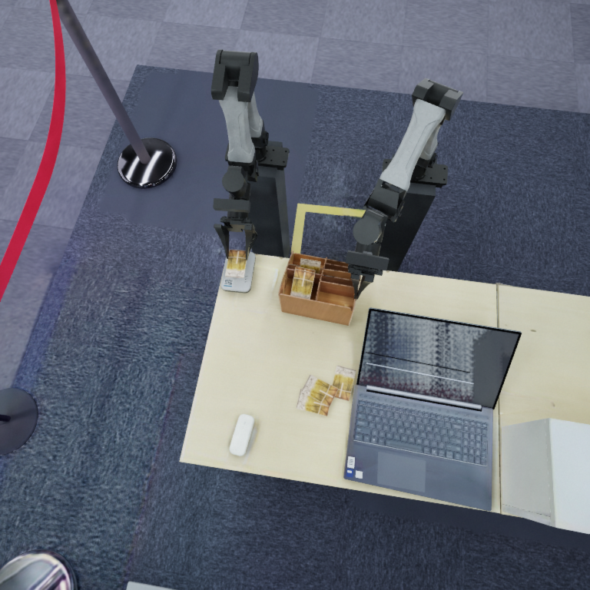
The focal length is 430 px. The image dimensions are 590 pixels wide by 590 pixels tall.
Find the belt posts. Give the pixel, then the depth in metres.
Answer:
(144, 172), 2.272 metres

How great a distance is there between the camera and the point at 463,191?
222.4cm

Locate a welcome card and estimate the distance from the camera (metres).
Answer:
(238,271), 1.210 metres

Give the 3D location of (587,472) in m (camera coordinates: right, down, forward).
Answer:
(0.565, 0.343, 0.834)

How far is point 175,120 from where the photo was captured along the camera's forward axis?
2429mm

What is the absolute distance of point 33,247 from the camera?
2.17 metres

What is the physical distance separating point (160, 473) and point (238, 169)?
133.3 cm

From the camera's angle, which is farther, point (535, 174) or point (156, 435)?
point (535, 174)

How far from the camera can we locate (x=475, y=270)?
6.792ft

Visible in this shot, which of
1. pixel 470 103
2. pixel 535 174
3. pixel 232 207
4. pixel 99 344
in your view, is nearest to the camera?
pixel 232 207

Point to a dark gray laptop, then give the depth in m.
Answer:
(451, 371), 1.085 m

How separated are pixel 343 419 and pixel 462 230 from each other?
1400 millimetres

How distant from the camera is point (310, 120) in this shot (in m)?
2.41

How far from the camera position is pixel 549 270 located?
2061 millimetres

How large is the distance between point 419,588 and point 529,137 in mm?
2233

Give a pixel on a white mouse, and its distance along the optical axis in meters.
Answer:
(240, 443), 1.084 meters

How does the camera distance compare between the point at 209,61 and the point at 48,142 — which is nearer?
the point at 48,142

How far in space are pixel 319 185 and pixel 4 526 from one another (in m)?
2.05

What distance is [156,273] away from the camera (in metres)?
2.10

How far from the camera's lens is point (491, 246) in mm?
2112

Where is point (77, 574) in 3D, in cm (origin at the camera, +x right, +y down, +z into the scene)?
(-84.1, 108.2, 166.9)
